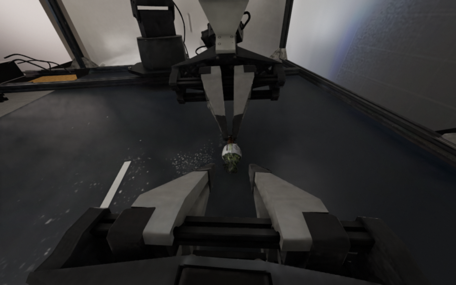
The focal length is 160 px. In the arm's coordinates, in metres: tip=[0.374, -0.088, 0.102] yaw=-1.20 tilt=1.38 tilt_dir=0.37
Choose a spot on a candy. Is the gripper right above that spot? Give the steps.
Candy: pixel (229, 167)
Going straight down, the gripper lands at: (232, 193)
Offset right in the picture ≈ -0.003 m
Offset up in the picture ≈ 0.006 m
Picture right, in the arm's axes = (cos(yaw), sin(yaw)) = (cos(-1.20), sin(-1.20)) = (0.362, -0.932)
Picture up, in the arm's axes = (-sin(yaw), cos(yaw)) = (0.932, 0.362)
Move = offset right × picture right + offset up × picture up = -0.003 × (0.362, -0.932) + 0.006 × (0.932, 0.362) = (0.005, 0.005) m
Target = tip + move = (0.374, -0.088) + (0.005, 0.005) = (0.379, -0.083) m
Distance to move = √(0.005² + 0.005²) = 0.007 m
Lined up (within 0.02 m)? 0.007 < 0.02, so yes
